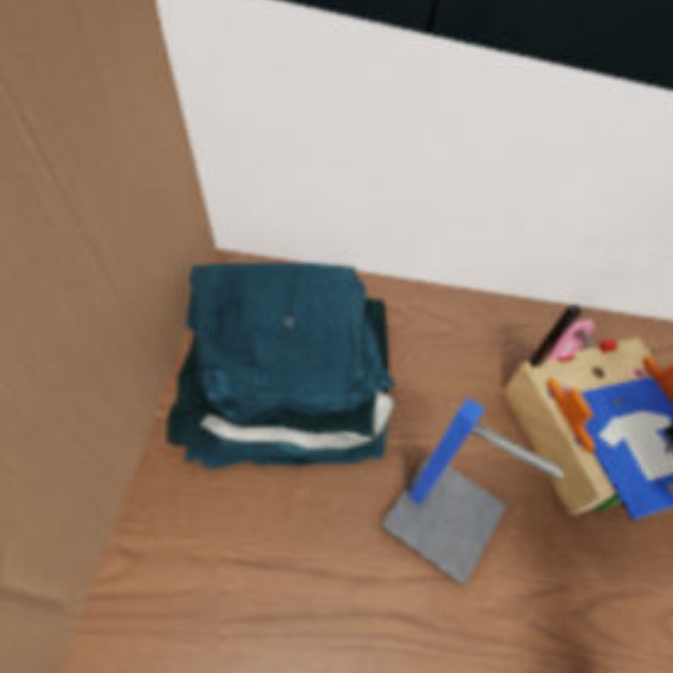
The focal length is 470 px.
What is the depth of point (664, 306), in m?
0.905
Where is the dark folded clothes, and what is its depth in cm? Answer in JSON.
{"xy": [342, 445], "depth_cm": 62.4}
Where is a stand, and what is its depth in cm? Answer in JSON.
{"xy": [454, 525], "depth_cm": 63.0}
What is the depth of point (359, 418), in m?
0.634
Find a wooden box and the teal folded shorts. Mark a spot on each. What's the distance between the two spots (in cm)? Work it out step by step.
Wooden box: pixel (544, 418), depth ≈ 68.7 cm
Teal folded shorts: pixel (313, 354), depth ≈ 63.6 cm
Offset across the image ≈ 34.5 cm
Depth offset = 68.7 - 63.6 = 5.1 cm
Distance = √(offset across the image² + depth offset²) = √(34.5² + 5.1²) = 34.9 cm
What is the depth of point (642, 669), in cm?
58.8
